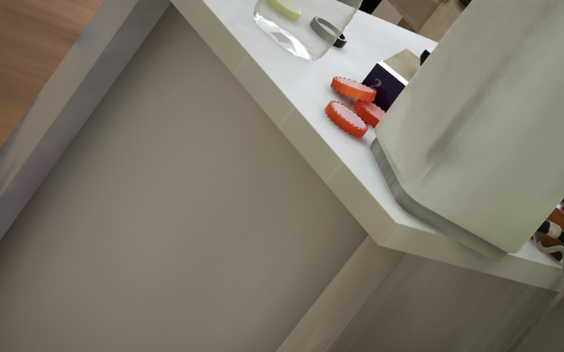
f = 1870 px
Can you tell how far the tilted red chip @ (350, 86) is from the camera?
Roughly 1.32 m.
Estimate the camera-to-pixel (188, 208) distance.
Roughly 1.34 m.
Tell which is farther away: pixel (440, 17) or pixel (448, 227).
Pixel (440, 17).
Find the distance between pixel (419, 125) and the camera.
Roughly 1.21 m.
